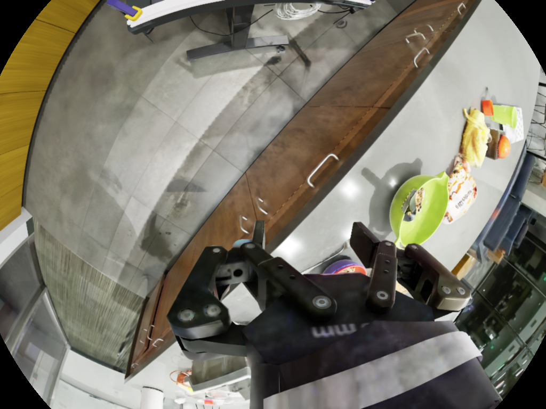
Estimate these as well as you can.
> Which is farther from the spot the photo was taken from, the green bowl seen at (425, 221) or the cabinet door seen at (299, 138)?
the cabinet door
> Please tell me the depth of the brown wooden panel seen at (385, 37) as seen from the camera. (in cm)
79cm
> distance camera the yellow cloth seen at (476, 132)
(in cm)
39cm
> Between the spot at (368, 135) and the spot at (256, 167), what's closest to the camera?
the spot at (368, 135)
